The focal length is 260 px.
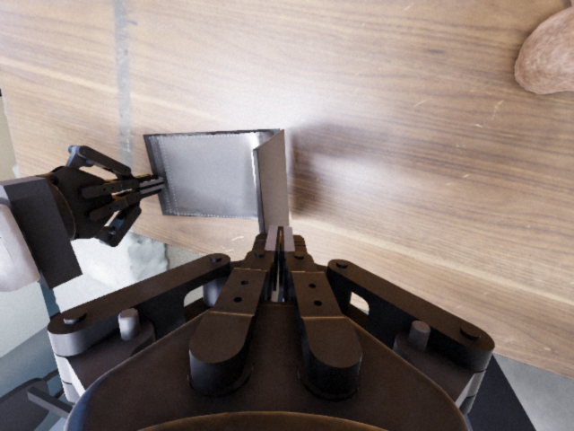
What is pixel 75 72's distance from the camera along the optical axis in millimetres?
355

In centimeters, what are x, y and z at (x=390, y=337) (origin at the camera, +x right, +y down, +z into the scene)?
(3.6, 4.2, 8.9)

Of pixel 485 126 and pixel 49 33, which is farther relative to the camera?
pixel 49 33

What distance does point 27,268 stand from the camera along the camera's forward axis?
19.6 centimetres

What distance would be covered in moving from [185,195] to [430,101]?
12.85 inches

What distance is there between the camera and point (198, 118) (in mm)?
339

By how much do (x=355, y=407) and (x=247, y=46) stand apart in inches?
13.35

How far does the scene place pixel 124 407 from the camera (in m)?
0.051

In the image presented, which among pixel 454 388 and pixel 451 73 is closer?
pixel 454 388

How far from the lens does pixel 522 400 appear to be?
1.002m

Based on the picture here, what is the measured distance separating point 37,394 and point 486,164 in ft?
6.178

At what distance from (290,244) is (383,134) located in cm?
22.5

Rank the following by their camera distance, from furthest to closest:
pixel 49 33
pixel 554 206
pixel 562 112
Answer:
pixel 49 33 → pixel 554 206 → pixel 562 112

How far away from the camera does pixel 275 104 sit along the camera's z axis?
31.0 centimetres

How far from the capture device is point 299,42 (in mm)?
280

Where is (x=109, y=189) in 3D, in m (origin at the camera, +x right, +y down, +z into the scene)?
(-0.208, -0.031, 0.304)

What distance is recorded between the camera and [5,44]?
36.4 centimetres

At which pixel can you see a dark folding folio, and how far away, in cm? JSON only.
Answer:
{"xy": [207, 189], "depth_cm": 35.6}
